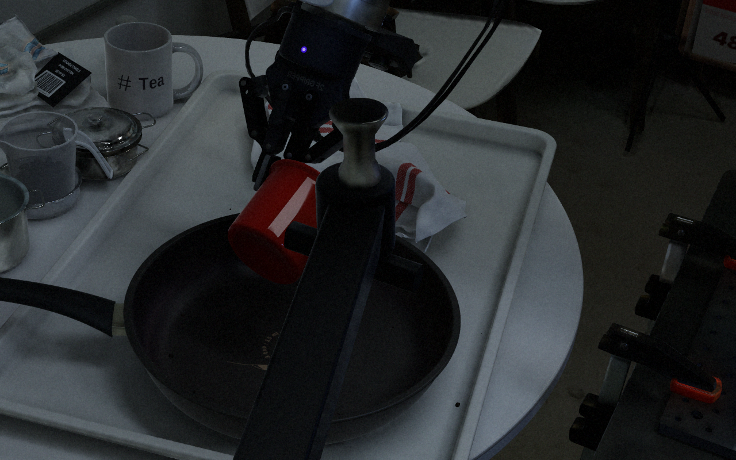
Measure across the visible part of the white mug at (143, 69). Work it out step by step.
Physical span ≈ 12.0 cm
Edge pixels: (105, 72), (202, 66)
Span in the image = √((202 - 105)² + (72 - 66)²) = 97 px
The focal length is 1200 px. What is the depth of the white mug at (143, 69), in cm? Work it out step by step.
Distance from the camera = focal length · physical span / span in the image = 1200 · 12.0 / 97 = 148.5 cm
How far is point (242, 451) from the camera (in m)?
0.32
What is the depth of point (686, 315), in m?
1.11
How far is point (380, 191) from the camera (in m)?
0.42
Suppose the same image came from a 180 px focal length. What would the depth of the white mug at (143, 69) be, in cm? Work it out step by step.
Distance from the camera = focal length · physical span / span in the image = 180 · 12.0 / 97 = 22.3 cm
